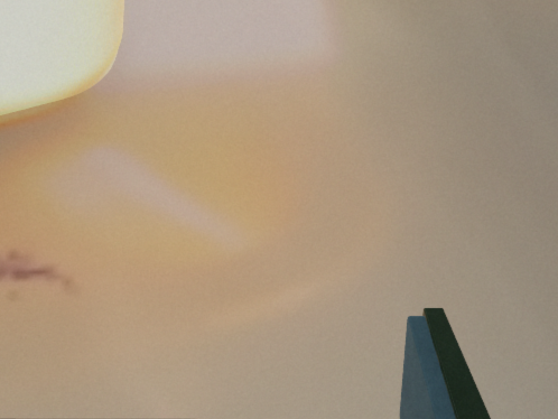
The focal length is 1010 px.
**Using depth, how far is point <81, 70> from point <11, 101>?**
Just about 0.030 m.

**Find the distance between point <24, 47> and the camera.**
The depth is 0.378 m.

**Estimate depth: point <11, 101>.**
Somewhere near 0.398 m.

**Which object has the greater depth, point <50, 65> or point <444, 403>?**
It would be point <50, 65>.

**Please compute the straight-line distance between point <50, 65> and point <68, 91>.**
About 0.020 m, straight-line.

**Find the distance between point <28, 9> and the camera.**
0.365 m or so.

